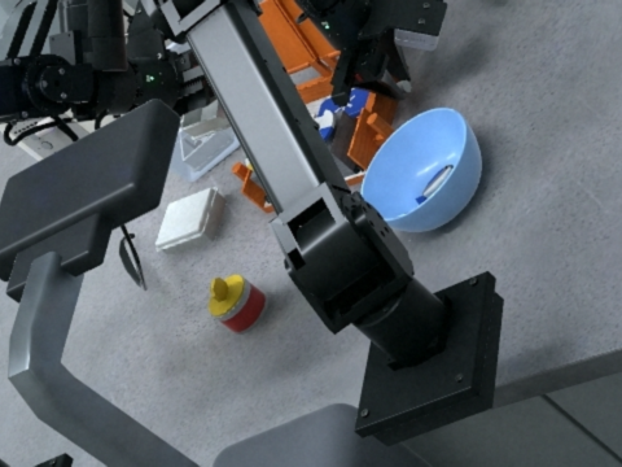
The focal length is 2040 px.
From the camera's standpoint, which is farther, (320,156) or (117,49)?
(117,49)

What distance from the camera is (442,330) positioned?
162.2 cm

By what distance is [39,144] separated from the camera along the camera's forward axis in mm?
2439

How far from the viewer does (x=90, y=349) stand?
7.463 ft

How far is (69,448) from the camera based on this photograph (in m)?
2.184

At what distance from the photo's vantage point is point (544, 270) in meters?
1.797

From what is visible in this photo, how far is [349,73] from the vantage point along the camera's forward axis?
2.022 metres

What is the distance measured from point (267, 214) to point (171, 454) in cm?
47.5

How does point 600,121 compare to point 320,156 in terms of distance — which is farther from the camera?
point 600,121

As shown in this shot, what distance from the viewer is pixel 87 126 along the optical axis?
2405mm

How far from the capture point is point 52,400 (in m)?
1.674

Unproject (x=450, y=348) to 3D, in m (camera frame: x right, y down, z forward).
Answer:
(0.110, 0.091, 1.615)

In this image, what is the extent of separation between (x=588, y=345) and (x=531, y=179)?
23.7cm

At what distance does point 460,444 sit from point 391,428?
0.930ft

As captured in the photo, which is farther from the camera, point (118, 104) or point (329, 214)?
point (118, 104)

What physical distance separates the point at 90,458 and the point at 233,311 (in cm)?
23.9

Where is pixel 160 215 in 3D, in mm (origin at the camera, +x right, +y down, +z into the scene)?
(-173, -20, 2340)

